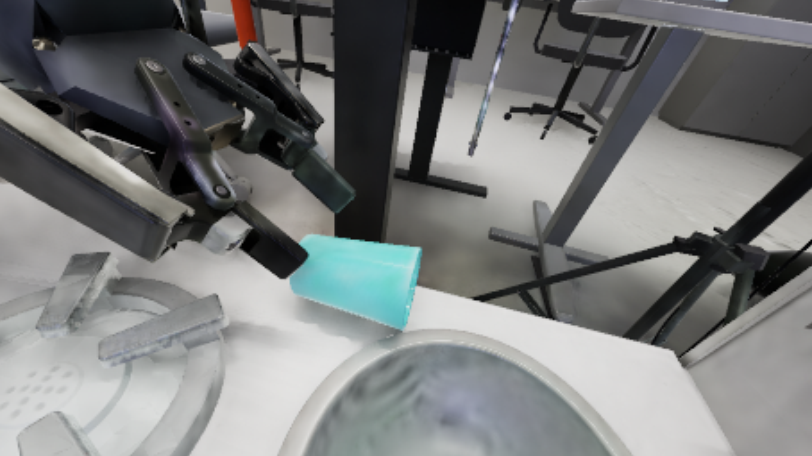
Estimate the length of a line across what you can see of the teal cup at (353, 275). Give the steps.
True size ~ 3.9 cm
Edge pixels: (345, 310), (363, 241)
Apparent size = sqrt((363 - 345)**2 + (310 - 241)**2) = 71 px
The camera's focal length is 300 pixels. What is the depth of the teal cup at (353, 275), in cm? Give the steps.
Depth = focal length * true size / apparent size = 300 * 3.9 / 71 = 16.5 cm
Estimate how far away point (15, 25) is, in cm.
10.2
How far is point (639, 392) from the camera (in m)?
0.17
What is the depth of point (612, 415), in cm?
15.5
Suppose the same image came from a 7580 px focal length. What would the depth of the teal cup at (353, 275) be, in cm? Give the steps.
Depth = focal length * true size / apparent size = 7580 * 3.9 / 71 = 416.4 cm
